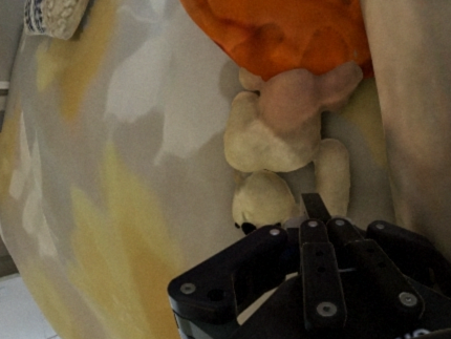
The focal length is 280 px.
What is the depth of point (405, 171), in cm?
11.7
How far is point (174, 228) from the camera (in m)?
0.294
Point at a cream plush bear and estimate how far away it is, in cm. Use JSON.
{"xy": [288, 138], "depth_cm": 19.7}
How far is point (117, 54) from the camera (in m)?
0.319
